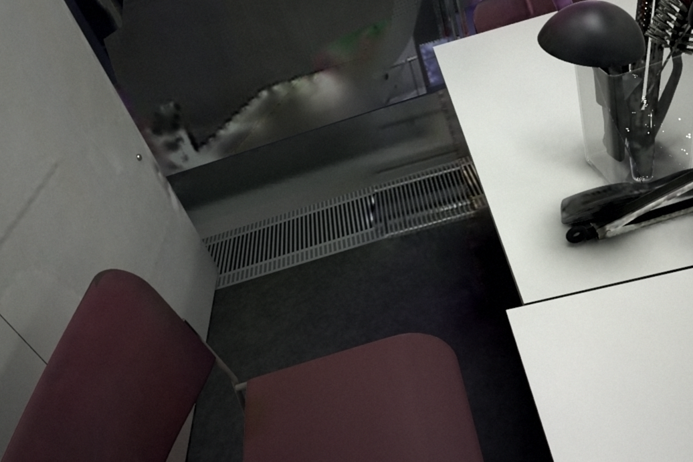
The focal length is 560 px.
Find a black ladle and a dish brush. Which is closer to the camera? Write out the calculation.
Black ladle: pixel (580, 33), depth ≈ 48.0 cm
Dish brush: pixel (657, 33), depth ≈ 56.9 cm
Compare the depths: 48.0 < 56.9
Answer: black ladle
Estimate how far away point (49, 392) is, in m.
0.647
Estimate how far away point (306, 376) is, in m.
0.952
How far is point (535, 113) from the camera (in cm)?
87.9
